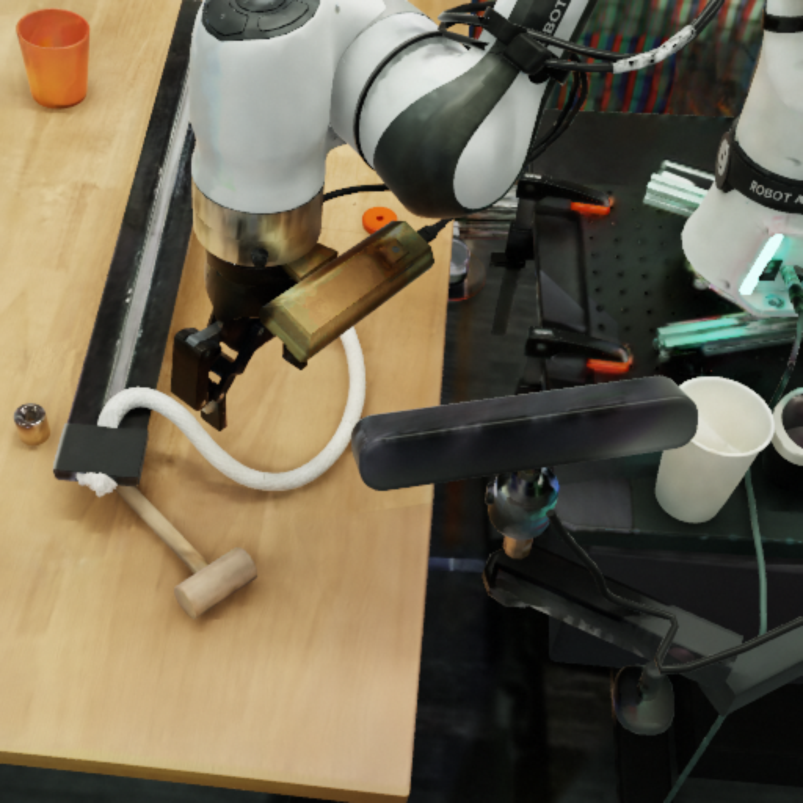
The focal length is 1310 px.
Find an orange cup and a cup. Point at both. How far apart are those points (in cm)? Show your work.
Orange cup: pixel (58, 69), depth ≈ 139.7 cm
Cup: pixel (686, 475), depth ≈ 112.2 cm
Difference in the image plane ≈ 74.0 cm
Depth difference = 139.7 - 112.2 = 27.5 cm
Total distance = √(difference in the image plane² + depth difference²) = √(74.0² + 27.5²) = 78.9 cm
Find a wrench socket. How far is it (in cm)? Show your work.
Location: (39, 430)
Opposite edges: (26, 403), (38, 445)
Apparent size = √((38 - 26)² + (445 - 403)²) = 44 px
Real size ≈ 3.8 cm
Distance = focal length · real size / apparent size = 1310 · 3.8 / 44 = 113.1 cm
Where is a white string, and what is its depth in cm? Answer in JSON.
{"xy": [199, 438], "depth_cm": 110.4}
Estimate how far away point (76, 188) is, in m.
1.364
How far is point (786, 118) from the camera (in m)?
1.146
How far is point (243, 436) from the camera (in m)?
1.175
